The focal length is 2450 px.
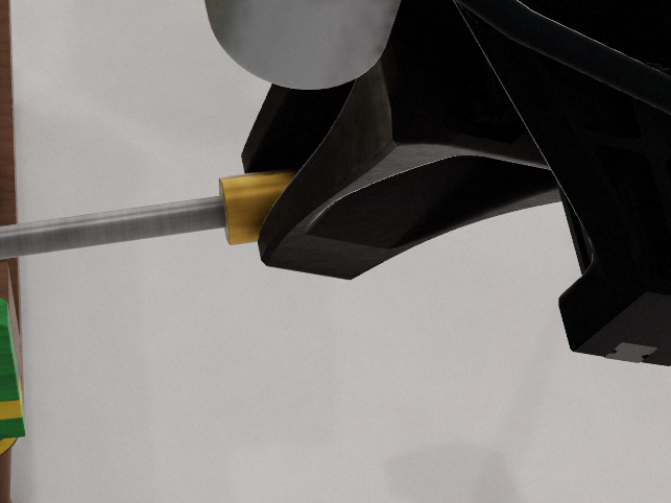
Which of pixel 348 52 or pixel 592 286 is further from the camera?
pixel 592 286

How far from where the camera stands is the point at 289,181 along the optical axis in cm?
45.0

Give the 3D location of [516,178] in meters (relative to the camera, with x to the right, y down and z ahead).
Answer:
(0.031, -0.013, 0.423)

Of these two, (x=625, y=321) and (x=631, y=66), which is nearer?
(x=631, y=66)

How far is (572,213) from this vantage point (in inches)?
15.08

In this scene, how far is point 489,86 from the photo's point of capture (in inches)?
15.39

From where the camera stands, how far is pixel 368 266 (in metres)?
0.45

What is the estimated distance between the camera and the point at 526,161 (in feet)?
1.30

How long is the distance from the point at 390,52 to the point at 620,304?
0.06 metres

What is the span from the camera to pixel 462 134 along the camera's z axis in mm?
385

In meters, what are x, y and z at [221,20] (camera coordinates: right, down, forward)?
(-0.015, -0.030, 0.321)

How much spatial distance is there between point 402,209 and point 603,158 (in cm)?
7.3

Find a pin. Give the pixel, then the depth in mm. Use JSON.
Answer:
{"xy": [248, 200], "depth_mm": 448}

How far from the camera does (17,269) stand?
0.54 meters

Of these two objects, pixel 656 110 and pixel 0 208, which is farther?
pixel 0 208

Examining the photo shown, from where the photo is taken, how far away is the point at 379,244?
0.45 m

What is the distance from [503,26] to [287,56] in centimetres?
3.0

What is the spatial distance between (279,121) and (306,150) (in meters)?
0.01
